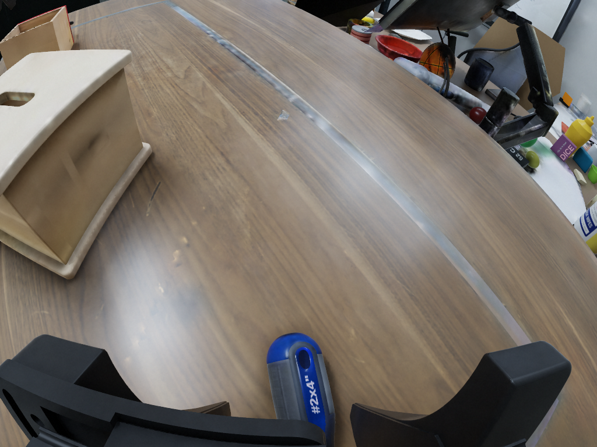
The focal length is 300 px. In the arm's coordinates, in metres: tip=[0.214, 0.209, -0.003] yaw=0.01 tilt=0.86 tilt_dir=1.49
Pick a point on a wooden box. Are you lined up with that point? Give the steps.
Wooden box: at (60, 178)
Going straight down, the gripper lands at: (289, 410)
Offset right in the picture ≈ -0.164 m
Offset up in the picture ≈ 0.118 m
Picture right, in the arm's axes = (cos(yaw), sin(yaw)) = (cos(0.01), sin(0.01)) = (1.000, 0.010)
Picture up, in the arm's axes = (-sin(yaw), cos(yaw)) = (-0.010, 1.000)
Move = offset right * picture right + offset up * picture up = -0.164 * (1.000, 0.010) + 0.118 * (-0.010, 1.000) = (-0.165, 0.116) m
Target = tip + move = (0.214, 0.209) + (-0.165, 0.116) = (0.049, 0.325) m
Distance to move = sqrt((-0.165)^2 + 0.116^2) = 0.202 m
Lined up (within 0.02 m)? 0.202 >= 0.02, so no
